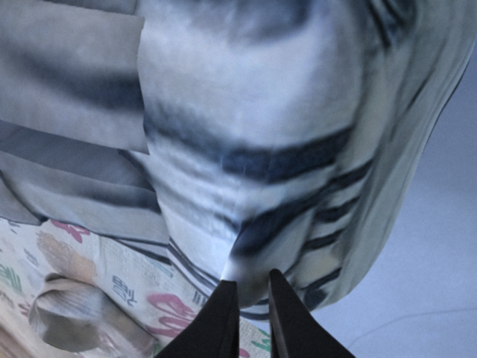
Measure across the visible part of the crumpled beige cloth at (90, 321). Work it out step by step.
Physical span ≈ 25.4 cm
Edge pixels: (32, 302), (154, 343)
Apparent span = √((154 − 32)² + (343 − 302)²) = 129 px
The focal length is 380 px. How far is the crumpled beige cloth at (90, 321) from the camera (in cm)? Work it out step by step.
Depth = focal length × physical span / apparent span = 380 × 25.4 / 129 = 74.8 cm
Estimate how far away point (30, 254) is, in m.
0.802
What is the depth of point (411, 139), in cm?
12.6
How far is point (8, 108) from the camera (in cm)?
13.0
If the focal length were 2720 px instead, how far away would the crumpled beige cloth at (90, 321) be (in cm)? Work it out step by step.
Depth = focal length × physical span / apparent span = 2720 × 25.4 / 129 = 535.6 cm
